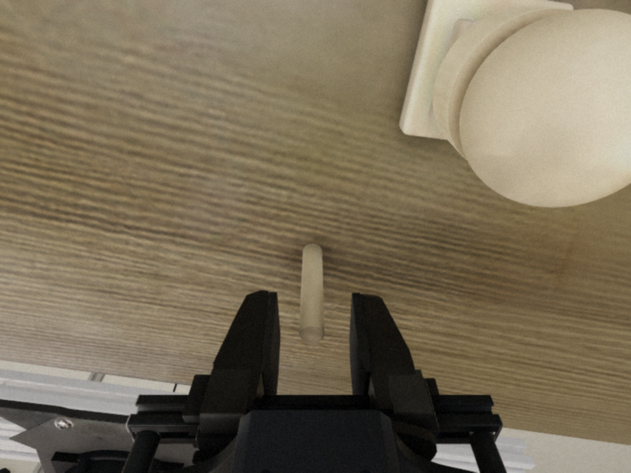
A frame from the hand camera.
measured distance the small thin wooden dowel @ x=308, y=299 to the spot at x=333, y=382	11.0 cm.
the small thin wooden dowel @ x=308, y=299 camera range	13.9 cm.
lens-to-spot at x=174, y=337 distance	20.4 cm.
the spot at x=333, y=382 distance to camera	22.6 cm.
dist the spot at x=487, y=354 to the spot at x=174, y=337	17.7 cm.
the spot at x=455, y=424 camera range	9.8 cm.
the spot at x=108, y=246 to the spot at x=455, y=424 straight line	15.8 cm.
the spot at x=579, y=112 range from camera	6.5 cm.
